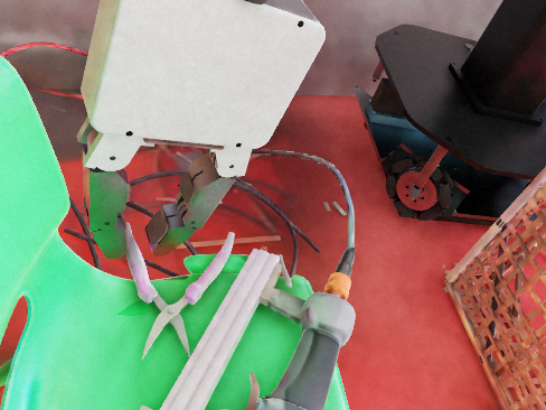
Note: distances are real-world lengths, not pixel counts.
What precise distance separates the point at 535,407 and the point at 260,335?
63.5cm

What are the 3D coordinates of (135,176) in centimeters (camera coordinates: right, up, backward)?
(-27.0, 5.6, -94.3)

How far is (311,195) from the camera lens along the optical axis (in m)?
1.033

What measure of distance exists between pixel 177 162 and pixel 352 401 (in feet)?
1.926

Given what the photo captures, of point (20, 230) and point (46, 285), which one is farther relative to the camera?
point (46, 285)

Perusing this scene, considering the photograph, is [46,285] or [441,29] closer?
[46,285]

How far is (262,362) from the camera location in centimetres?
46.1

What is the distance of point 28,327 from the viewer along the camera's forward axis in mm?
393

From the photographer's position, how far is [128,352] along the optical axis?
445 mm

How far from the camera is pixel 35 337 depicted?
398 millimetres

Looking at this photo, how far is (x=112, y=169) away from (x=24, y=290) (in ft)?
0.385

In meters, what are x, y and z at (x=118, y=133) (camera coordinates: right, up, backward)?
(-0.116, 0.053, -0.360)

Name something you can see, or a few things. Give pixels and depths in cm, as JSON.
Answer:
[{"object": "thin hose", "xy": [340, 180], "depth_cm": 58.2}, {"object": "purple handled snips", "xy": [205, 281], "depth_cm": 48.2}]

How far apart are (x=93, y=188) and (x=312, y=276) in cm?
55.7

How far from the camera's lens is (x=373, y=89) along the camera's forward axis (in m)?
1.365

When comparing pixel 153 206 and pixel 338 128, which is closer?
pixel 153 206

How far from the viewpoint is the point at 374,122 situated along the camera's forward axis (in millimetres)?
1036

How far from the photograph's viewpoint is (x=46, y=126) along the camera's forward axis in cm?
97.5
